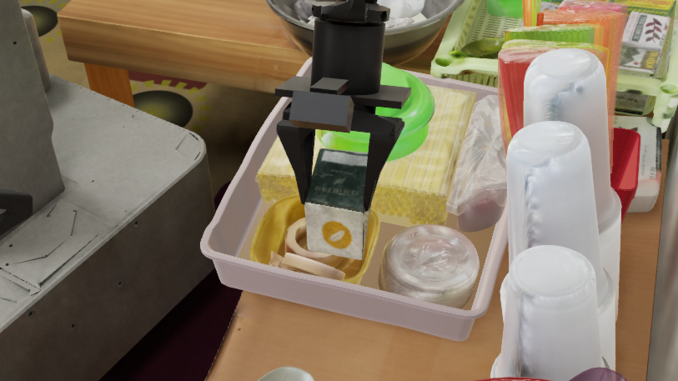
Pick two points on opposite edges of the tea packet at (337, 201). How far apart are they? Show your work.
Real size ≈ 9.4 cm
Edge pixels: (330, 254), (345, 151)
Size in the image = √((345 - 330)² + (254 - 151)²) = 104 px
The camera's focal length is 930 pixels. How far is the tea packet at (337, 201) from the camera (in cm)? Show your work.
Distance from the camera = focal length × real size / size in the image = 930 × 9.4 / 104 = 84.1 cm
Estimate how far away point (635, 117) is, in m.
1.09
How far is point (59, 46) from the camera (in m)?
1.85
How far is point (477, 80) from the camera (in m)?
1.14
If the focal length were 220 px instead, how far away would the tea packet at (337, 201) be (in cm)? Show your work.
Distance from the camera = focal length × real size / size in the image = 220 × 9.4 / 104 = 19.9 cm
